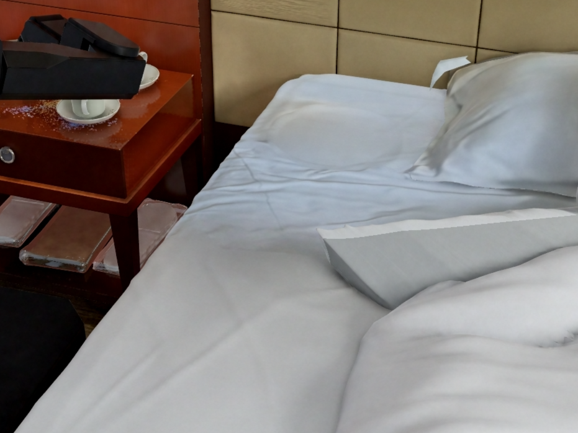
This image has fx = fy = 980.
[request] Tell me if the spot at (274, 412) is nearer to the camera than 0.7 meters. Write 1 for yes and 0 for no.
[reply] 0
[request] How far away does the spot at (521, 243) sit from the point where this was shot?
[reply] 1.45 meters
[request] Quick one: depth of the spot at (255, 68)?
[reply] 2.35 meters
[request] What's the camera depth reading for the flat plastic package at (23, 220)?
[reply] 2.44 meters
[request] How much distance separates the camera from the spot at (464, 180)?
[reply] 1.82 meters
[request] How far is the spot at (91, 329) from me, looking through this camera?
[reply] 2.29 meters
